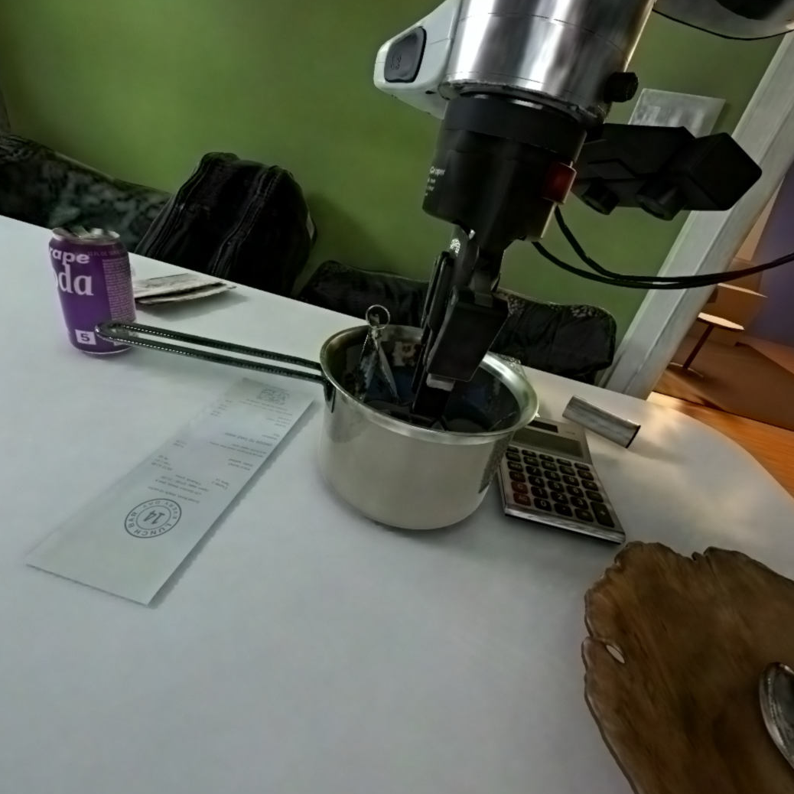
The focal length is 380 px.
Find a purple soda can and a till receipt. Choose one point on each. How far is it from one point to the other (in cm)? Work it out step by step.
Purple soda can: pixel (77, 261), depth ≈ 36.5 cm
Till receipt: pixel (224, 443), depth ≈ 33.5 cm
Gap in the image plane ≈ 22.8 cm
Depth gap = 36.5 - 33.5 = 3.0 cm
Straight-line distance = √(gap in the image plane² + depth gap²) = √(22.8² + 3.0²) = 23.0 cm
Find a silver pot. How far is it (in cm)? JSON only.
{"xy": [367, 453], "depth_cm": 26.4}
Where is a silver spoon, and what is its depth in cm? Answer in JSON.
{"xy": [785, 696], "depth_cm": 21.9}
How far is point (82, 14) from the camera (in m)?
1.164
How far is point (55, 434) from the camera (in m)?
0.308
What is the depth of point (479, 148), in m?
0.185
